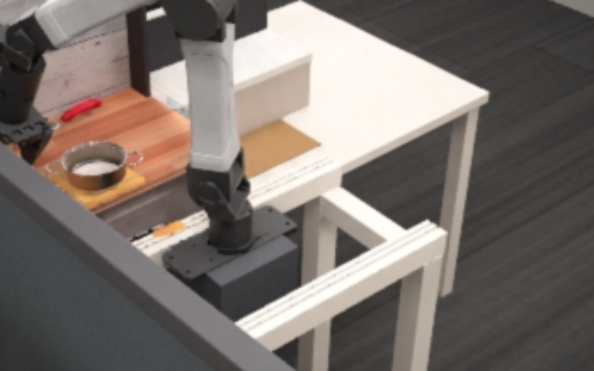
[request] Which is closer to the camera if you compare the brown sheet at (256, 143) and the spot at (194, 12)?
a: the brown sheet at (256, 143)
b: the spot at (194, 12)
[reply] b
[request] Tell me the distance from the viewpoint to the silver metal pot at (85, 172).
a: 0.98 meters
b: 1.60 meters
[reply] b
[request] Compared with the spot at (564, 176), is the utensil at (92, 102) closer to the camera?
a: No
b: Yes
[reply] b
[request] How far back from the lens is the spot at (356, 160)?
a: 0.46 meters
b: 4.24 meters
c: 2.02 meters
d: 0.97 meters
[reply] c
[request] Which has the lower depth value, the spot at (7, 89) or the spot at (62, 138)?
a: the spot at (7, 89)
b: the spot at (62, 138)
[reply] a
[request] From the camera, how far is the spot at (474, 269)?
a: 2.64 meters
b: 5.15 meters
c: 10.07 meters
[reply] a
